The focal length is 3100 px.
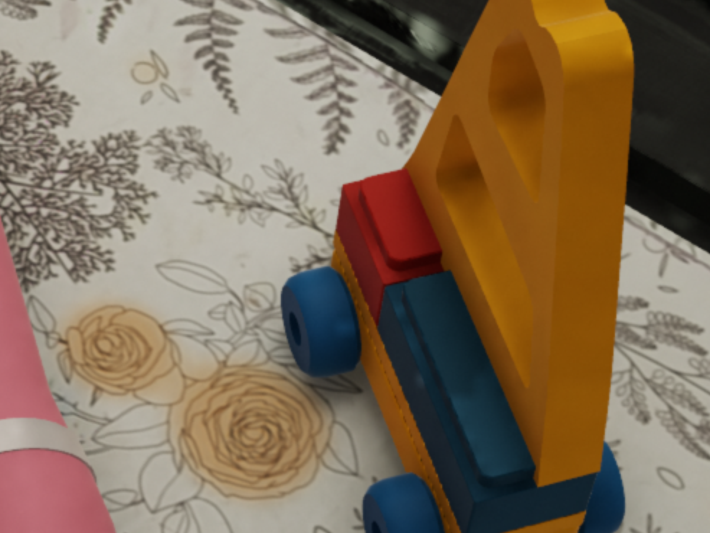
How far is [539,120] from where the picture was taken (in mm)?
701

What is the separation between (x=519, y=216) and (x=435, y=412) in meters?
0.065

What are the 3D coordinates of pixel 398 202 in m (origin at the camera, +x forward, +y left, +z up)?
(0.768, -0.011, 0.016)

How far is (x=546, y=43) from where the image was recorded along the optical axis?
0.655 metres

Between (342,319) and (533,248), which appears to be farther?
(342,319)

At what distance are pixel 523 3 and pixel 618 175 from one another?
43 mm

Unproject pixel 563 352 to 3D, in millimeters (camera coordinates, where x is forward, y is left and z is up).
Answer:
(701, -47, -19)

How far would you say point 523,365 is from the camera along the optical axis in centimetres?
72.6

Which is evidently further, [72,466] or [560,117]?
[72,466]

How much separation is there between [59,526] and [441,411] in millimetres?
95

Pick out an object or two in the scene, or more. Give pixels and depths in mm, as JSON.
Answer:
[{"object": "colourful toy block vehicle", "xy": [475, 278], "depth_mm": 740}, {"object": "pink rod", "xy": [41, 502], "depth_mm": 723}]

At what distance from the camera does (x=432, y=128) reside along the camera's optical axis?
746 mm

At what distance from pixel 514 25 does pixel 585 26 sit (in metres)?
0.023

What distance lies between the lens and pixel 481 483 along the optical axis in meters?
0.729

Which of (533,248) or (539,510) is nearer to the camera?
(533,248)

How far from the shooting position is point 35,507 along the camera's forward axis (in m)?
0.721

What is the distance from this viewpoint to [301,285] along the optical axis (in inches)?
30.98

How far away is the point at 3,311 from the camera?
0.765 metres
